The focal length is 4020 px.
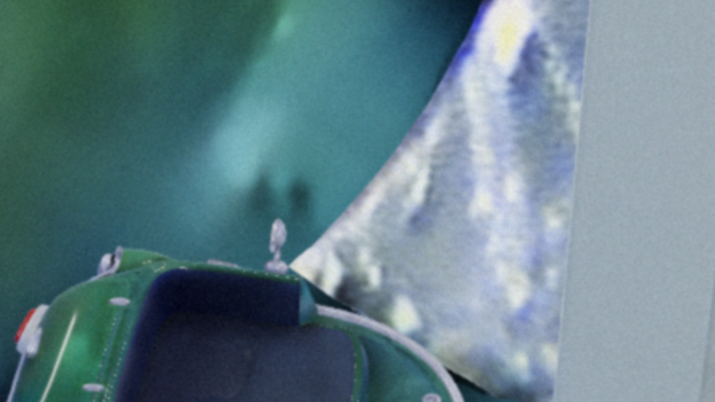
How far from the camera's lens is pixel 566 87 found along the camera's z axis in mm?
1677

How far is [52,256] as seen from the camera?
1666mm

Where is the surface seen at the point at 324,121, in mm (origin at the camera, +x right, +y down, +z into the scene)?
(-14, -34, 1730)

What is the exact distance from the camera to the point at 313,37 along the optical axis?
1.768m

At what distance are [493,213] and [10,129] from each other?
0.726ft

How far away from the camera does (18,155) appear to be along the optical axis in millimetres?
1709

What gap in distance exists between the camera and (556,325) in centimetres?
162.3

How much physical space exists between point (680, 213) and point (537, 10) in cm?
78.8

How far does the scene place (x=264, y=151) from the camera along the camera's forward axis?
1.715 meters

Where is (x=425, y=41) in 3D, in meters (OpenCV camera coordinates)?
(0.030, -0.070, 1.769)

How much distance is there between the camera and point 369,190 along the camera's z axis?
1647 mm

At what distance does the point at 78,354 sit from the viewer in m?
1.545

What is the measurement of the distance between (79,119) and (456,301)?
20.1cm

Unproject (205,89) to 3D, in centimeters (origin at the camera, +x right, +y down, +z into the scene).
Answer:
(-6.6, -4.8, 174.2)

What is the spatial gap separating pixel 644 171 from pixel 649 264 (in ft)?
0.095

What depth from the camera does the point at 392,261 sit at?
163.6cm
